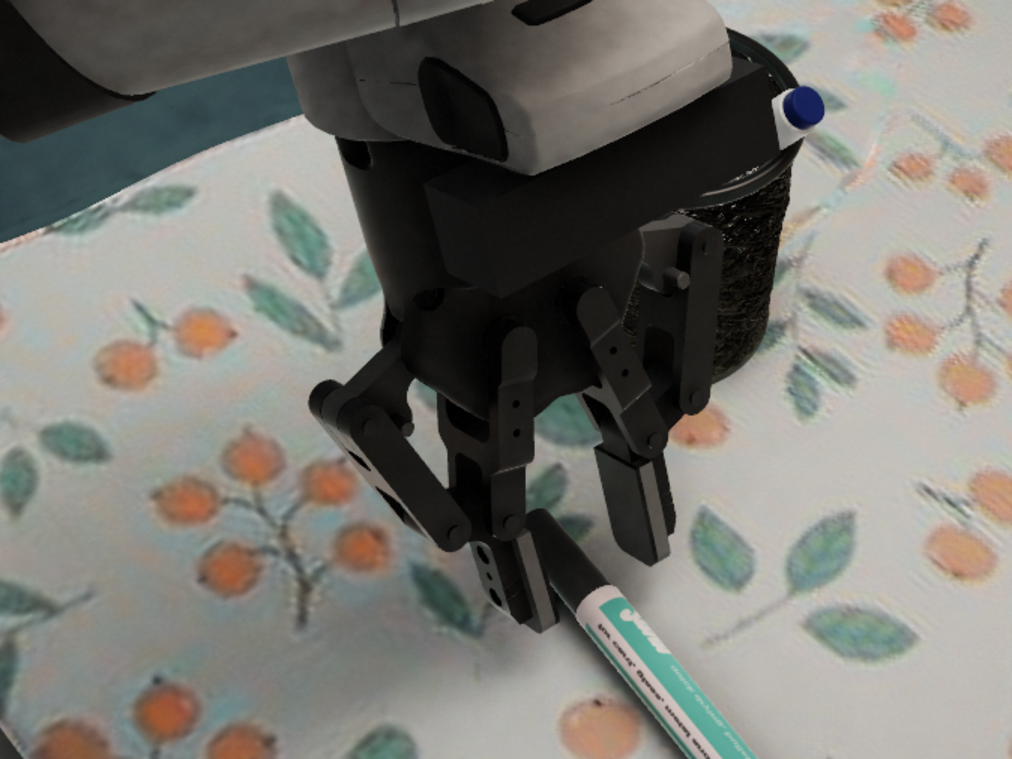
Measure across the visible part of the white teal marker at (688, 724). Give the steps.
True size ≈ 1.6 cm
Endpoints: (672, 738), (713, 704)
Apparent size = √((713 − 672)² + (738 − 704)²) = 53 px
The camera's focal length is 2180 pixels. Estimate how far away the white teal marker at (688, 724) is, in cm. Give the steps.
Depth = focal length × true size ÷ apparent size = 2180 × 1.6 ÷ 53 = 65.8 cm
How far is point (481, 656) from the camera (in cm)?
68.5
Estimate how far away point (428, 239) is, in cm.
58.3
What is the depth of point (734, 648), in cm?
69.0
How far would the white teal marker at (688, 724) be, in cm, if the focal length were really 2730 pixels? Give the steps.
Depth = focal length × true size ÷ apparent size = 2730 × 1.6 ÷ 53 = 82.4 cm
